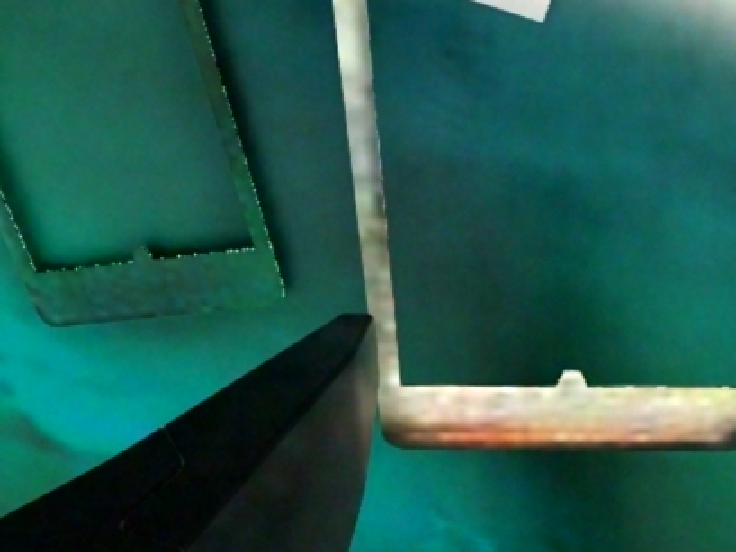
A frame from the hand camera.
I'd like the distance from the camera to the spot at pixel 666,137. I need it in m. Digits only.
0.14
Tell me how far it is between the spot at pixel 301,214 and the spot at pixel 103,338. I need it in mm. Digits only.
52
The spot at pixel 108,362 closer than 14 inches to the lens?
yes
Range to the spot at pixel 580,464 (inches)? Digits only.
7
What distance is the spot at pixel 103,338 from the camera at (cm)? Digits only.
19
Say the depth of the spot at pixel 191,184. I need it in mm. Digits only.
166
